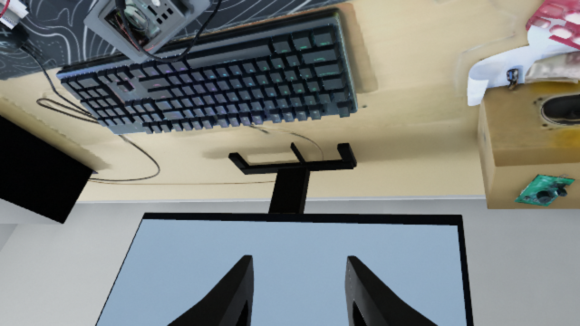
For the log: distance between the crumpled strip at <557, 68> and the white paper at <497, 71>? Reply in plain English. The distance from the crumpled strip at <557, 68> to the white paper at <497, 71> is 5.3 cm.
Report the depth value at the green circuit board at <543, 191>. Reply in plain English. Relative to the camera, the green circuit board at <543, 191> sits at a depth of 34.1 cm.
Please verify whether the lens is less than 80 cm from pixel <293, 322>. Yep
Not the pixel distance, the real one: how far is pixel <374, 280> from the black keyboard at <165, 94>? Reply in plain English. The actual distance between pixel <374, 280> and the black keyboard at <165, 94> is close to 44.0 cm.
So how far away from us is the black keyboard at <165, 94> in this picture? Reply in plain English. From where the picture was taken, the black keyboard at <165, 94> is about 45.7 cm away.
